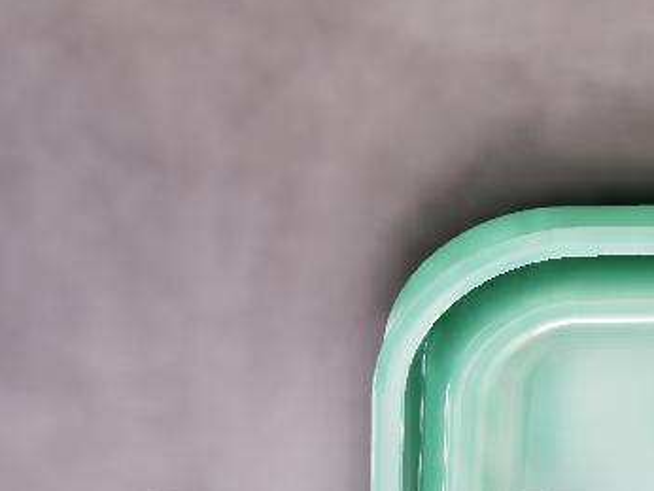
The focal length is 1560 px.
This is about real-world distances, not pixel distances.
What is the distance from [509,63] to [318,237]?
2.8 centimetres

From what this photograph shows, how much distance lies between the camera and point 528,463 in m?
0.174

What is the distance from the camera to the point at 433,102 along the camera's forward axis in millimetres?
155

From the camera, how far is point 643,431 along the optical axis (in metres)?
0.171

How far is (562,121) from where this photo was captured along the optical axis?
0.156 m

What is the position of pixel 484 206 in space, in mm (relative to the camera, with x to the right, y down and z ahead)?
(16, -4, 161)

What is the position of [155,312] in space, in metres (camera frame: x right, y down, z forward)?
(-0.019, 0.007, 0.170)

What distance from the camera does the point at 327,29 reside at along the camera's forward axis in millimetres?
151

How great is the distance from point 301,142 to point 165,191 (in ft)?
0.051

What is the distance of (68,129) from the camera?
0.158 metres

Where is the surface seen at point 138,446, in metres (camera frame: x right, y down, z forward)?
(-0.022, 0.023, 0.181)

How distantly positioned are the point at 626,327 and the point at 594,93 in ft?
0.085

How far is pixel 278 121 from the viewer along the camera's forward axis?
15.7cm

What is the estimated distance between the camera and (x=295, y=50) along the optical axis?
6.00 inches

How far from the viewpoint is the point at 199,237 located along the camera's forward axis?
16.5cm
